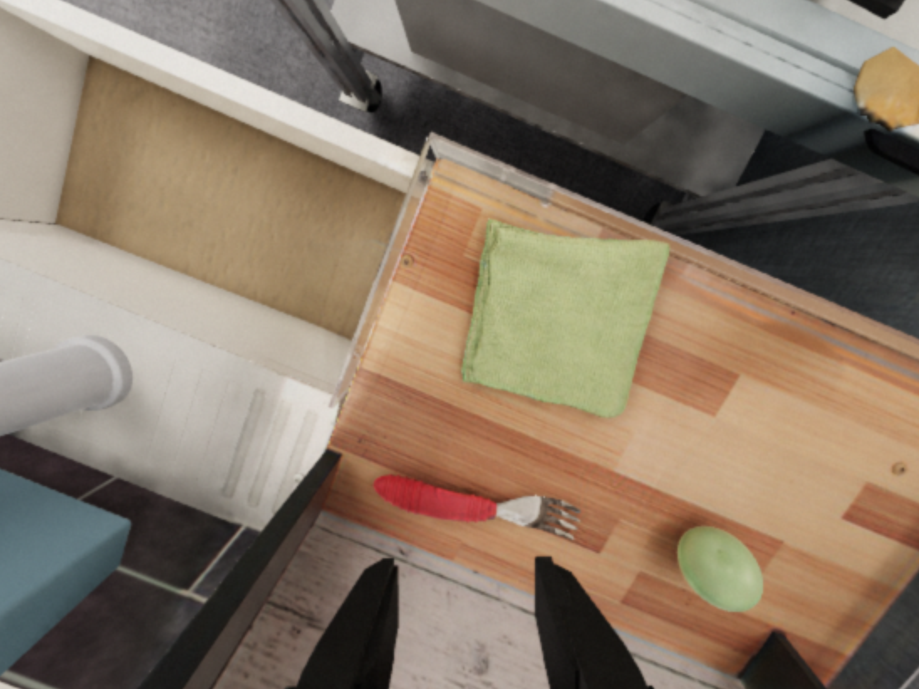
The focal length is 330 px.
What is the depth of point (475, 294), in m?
0.20
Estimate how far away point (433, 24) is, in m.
0.40
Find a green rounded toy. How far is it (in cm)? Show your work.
Position in the image: (716, 577)
Edges: (696, 593), (744, 544)
Apparent span = √((744 - 696)² + (593 - 544)²) = 69 px
True span ≈ 4.0 cm
Depth = focal length × true span / apparent span = 330 × 4.0 / 69 = 19.1 cm
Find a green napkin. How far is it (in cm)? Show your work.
Position in the image: (525, 332)
Edges: (474, 301), (645, 332)
Apparent span = √((645 - 474)² + (332 - 301)²) = 174 px
True span ≈ 10.1 cm
Depth = focal length × true span / apparent span = 330 × 10.1 / 174 = 19.2 cm
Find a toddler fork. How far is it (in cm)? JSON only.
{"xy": [532, 510], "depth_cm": 21.8}
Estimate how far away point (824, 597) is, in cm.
22.3
